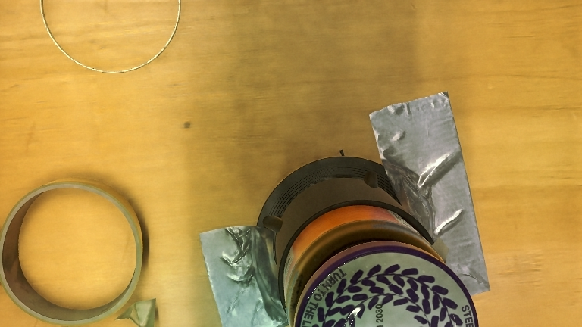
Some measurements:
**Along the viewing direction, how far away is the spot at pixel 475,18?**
0.314 m

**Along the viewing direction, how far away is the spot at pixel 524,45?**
0.316 m

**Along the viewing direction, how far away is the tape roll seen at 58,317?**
0.303 m

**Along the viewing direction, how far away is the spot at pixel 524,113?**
0.320 m

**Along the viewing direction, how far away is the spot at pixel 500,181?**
0.323 m

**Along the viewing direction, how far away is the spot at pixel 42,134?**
0.313 m

